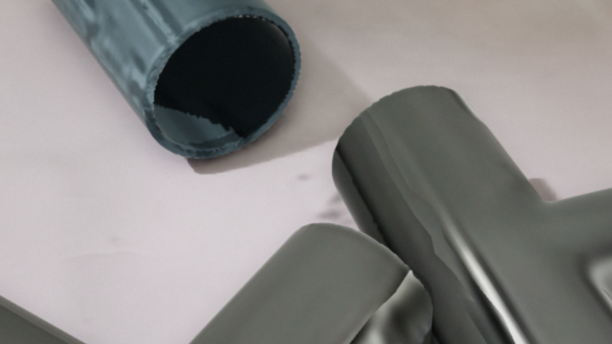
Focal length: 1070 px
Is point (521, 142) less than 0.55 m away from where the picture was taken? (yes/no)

yes

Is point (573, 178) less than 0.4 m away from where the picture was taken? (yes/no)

yes

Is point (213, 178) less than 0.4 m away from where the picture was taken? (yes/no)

yes

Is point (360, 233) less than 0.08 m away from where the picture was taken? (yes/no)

no

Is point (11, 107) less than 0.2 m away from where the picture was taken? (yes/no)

no

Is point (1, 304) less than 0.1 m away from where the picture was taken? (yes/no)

no

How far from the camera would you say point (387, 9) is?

0.277 m

